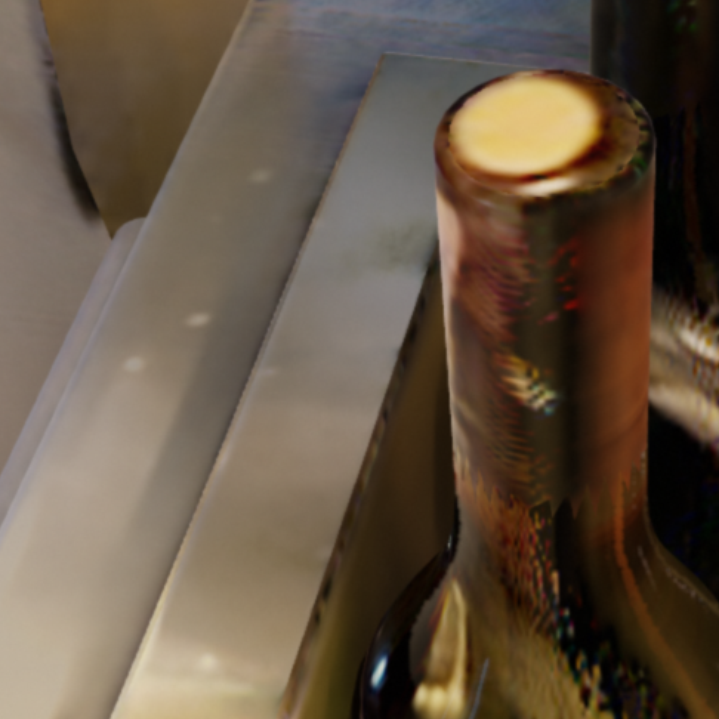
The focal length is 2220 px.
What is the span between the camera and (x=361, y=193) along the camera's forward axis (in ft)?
1.38

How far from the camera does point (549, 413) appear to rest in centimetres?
28.4

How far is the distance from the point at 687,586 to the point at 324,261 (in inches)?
4.18

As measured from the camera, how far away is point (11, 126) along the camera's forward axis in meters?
0.52

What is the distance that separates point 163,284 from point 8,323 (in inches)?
6.14

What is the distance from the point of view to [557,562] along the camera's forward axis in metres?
0.30

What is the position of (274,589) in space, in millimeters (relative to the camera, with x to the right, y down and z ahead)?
(-14, 37, 354)

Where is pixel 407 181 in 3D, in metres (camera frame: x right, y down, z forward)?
(0.009, -0.034, 0.422)

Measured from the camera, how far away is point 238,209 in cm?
43.7

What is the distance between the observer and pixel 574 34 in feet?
1.53

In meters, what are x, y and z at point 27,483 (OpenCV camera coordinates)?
(-0.058, 0.022, 0.390)

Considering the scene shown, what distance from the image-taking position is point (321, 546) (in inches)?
14.16

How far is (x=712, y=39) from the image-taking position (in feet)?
1.12

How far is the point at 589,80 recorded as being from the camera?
0.28 meters

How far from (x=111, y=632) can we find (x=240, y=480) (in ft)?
0.11

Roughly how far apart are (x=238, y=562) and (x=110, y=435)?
49 millimetres
